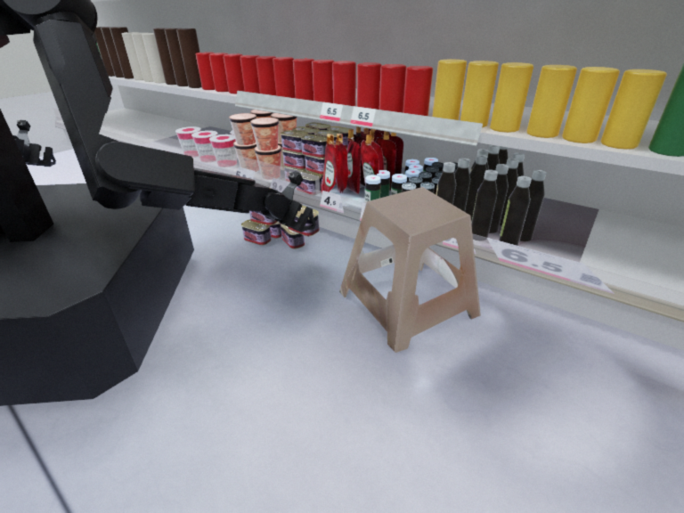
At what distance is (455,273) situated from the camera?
3.285ft

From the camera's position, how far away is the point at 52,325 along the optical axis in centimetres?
64.2

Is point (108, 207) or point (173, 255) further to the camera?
point (173, 255)

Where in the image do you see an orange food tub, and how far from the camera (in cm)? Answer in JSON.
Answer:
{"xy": [262, 138], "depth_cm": 137.5}

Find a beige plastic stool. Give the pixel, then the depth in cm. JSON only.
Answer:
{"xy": [421, 227], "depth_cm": 82.3}

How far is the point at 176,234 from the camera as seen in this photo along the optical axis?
3.482 ft

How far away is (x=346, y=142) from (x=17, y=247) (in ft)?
3.203

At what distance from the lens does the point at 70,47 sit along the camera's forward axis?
2.309ft

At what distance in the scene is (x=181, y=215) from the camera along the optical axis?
3.624 ft

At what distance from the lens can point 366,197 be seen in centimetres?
121.7

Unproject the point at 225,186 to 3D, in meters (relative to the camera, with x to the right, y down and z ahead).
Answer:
(-0.252, -0.152, 0.841)

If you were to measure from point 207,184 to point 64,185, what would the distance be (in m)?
0.594

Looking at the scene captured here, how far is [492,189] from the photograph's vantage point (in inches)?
38.59

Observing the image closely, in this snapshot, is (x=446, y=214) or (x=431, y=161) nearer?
(x=446, y=214)

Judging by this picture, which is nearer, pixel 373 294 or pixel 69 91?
pixel 69 91

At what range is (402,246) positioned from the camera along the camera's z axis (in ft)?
2.704

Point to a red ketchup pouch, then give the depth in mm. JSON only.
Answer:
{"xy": [330, 171], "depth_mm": 1256}

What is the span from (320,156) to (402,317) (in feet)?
2.218

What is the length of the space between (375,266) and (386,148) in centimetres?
43.4

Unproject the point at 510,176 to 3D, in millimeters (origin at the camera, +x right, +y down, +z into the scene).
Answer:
(459, -217, 1053)
